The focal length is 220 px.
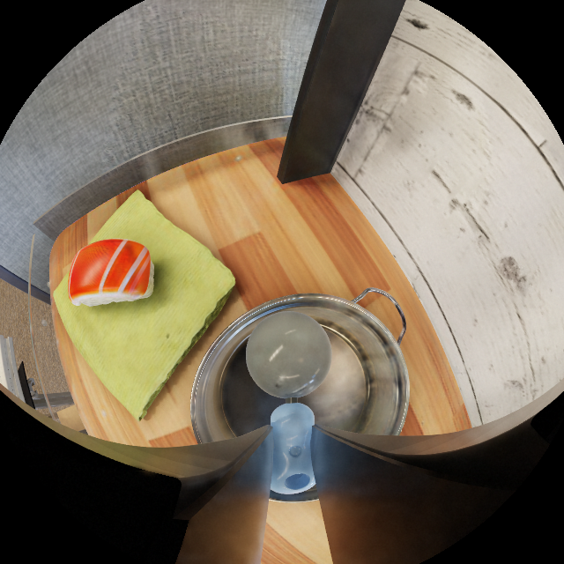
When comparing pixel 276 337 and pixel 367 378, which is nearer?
pixel 276 337

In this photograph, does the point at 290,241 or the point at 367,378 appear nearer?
the point at 367,378

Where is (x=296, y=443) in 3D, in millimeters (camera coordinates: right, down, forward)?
(5, 60, 65)

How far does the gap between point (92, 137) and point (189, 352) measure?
7.01 inches

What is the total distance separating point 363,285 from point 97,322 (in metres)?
0.163

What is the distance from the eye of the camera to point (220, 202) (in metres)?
0.135

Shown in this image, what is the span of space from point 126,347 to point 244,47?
225 mm

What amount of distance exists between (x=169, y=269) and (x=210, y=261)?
0.077 ft

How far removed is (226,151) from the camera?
15.3 centimetres

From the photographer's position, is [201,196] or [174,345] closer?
[174,345]

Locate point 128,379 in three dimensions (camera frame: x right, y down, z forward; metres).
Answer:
(-0.080, 0.050, 0.084)

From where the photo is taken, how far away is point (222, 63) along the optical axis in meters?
0.103

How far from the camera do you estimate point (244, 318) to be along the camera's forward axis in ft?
0.275

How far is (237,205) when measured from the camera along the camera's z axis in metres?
0.135

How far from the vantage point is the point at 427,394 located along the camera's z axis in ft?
0.361

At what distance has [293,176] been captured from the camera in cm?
14.3

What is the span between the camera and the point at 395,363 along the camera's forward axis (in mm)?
90
